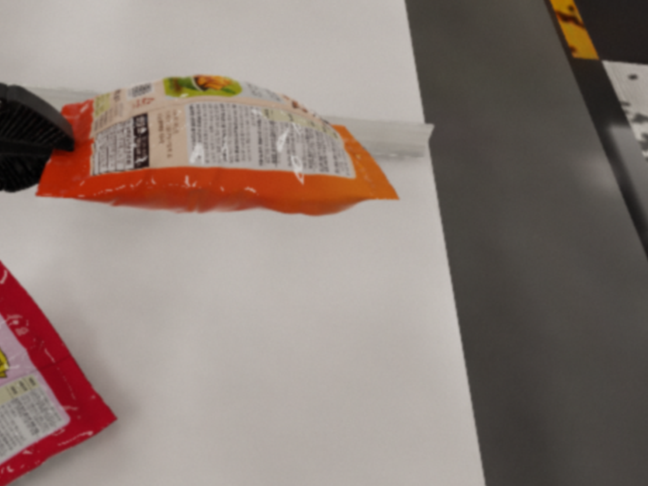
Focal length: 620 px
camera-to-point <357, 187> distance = 390 mm.
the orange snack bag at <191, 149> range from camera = 369 mm.
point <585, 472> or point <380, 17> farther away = Point <585, 472>.
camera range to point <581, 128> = 1999 mm.
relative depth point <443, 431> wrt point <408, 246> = -114 mm.
